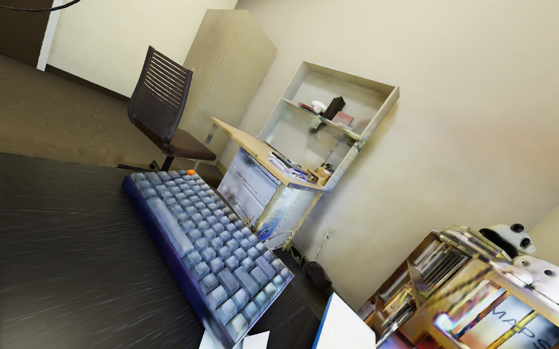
What's the camera's distance to the spot at pixel (34, 151) (metres)?
Roughly 1.144 m from the viewpoint.
What's the camera's distance to the spot at pixel (165, 130) (metres)?
Roughly 1.105 m from the viewpoint.
What's the camera's distance to the keyboard located at (237, 286) (metres)?
Roughly 0.217 m from the viewpoint.
What's the camera's distance to the spot at pixel (267, 208) (metres)?
Roughly 1.096 m from the viewpoint.
What's the camera's distance to the office chair located at (162, 116) (metres)?
Roughly 1.099 m from the viewpoint.
What's the camera's distance to the spot at pixel (223, 333) (metres)?
Roughly 0.178 m from the viewpoint.
